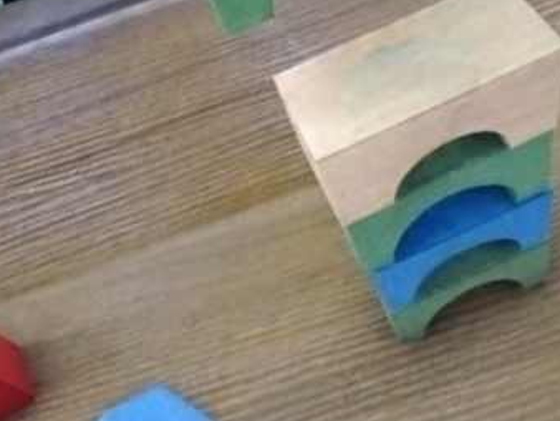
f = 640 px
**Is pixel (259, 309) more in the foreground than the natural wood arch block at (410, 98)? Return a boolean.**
False

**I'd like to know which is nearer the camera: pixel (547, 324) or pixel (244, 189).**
Pixel (547, 324)

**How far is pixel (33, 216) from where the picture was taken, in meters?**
~0.320m

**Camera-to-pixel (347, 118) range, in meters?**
~0.140m

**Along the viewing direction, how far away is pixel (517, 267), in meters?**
~0.213m

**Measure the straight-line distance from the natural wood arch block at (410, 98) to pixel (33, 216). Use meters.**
~0.234m

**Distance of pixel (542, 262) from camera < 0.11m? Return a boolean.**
False

